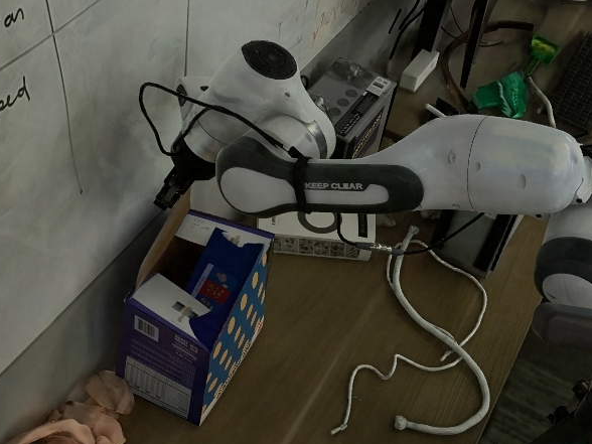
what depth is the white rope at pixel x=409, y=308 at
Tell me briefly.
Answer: About 1.73 meters.
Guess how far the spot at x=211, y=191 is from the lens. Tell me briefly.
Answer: Close to 1.71 meters.
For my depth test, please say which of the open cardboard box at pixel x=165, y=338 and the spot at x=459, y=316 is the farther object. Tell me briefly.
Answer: Looks like the spot at x=459, y=316.
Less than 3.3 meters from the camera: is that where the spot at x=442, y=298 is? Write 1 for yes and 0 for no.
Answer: 1
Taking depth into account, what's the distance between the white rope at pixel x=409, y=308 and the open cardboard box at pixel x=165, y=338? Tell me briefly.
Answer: 0.53 meters
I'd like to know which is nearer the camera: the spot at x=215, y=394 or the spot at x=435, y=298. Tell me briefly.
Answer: Closer: the spot at x=215, y=394
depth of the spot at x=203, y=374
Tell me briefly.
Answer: About 1.41 meters.
